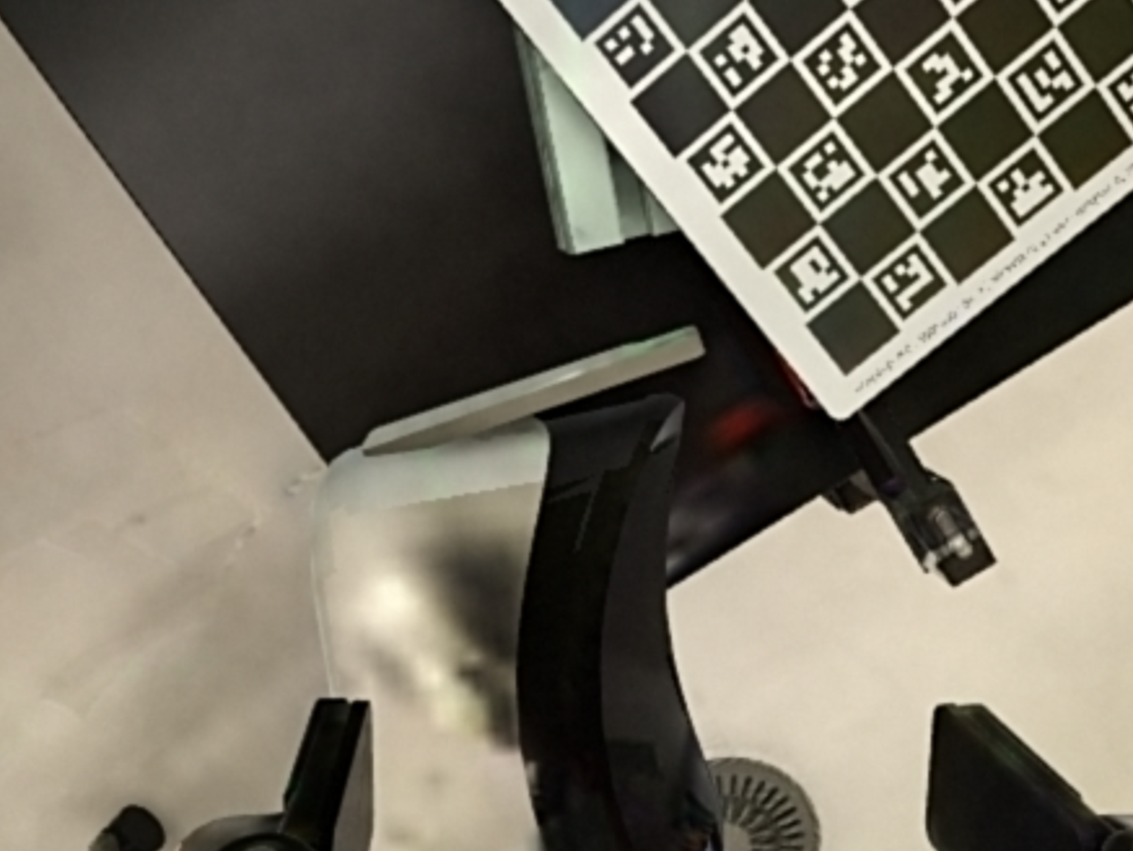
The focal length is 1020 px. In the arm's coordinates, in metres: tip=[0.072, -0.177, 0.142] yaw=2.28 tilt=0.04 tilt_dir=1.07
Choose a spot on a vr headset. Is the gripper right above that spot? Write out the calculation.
Vr headset: at (532, 579)
Spot straight below the gripper: (556, 511)
Gap right in the picture ~ -0.007 m
Gap up in the picture ~ -0.018 m
Picture right, in the arm's axes = (cos(yaw), sin(yaw)) = (cos(2.28), sin(2.28)) = (-0.651, 0.759)
Picture up, in the arm's axes = (-sin(yaw), cos(yaw)) = (-0.759, -0.651)
Move = gap right * picture right + gap up * picture up = -0.007 * (-0.651, 0.759) + (-0.018) * (-0.759, -0.651) = (0.018, 0.006) m
Target = tip + move = (0.072, -0.177) + (0.018, 0.006) = (0.090, -0.171) m
Length of the move = sqrt(0.018**2 + 0.006**2) = 0.019 m
Lined up (within 0.02 m)? 0.019 < 0.02, so yes
